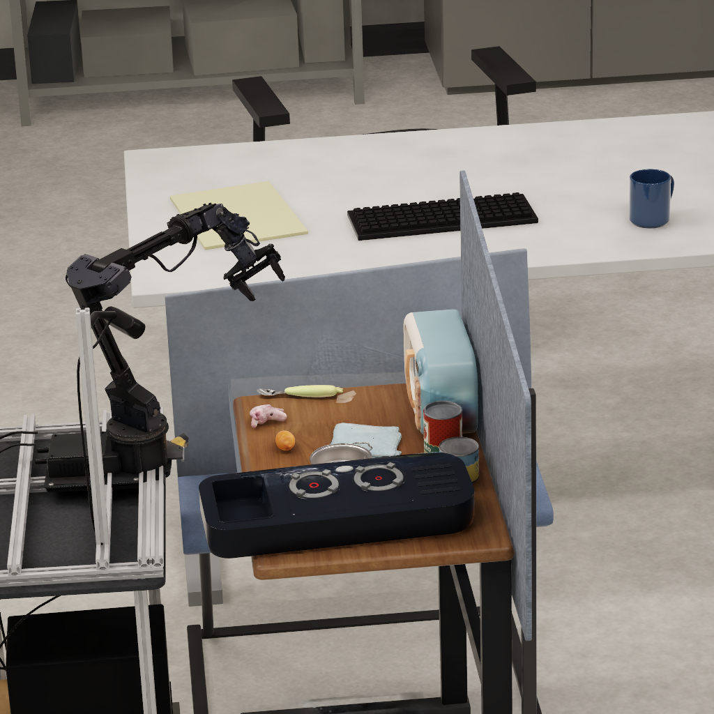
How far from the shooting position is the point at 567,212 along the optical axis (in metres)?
5.117

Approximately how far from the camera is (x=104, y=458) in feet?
13.927

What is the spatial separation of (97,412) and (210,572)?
993mm

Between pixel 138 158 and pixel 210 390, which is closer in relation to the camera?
pixel 210 390

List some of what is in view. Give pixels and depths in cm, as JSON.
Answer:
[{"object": "keyboard", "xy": [367, 219], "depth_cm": 507.8}, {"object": "spoon", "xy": [311, 389], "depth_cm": 447.7}, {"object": "pink toy animal", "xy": [261, 412], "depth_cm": 438.9}, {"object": "toy stove", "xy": [390, 501], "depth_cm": 402.4}, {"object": "mug", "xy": [652, 203], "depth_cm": 500.3}]

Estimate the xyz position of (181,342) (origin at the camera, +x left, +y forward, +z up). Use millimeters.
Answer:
(308, 4530, 26)

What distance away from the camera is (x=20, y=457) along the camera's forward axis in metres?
4.314

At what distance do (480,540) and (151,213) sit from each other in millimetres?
1427

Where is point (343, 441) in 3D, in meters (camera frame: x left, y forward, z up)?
(0.023, 4.321, -0.141)

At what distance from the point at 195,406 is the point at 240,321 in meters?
0.187

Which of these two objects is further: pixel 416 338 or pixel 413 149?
pixel 413 149

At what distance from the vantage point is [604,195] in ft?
17.020

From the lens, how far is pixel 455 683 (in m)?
4.776

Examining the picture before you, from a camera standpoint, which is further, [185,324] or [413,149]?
[413,149]

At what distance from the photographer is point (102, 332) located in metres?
3.983

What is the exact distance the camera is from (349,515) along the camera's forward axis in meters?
3.993

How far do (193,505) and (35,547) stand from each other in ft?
1.633

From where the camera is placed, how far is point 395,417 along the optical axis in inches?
173.66
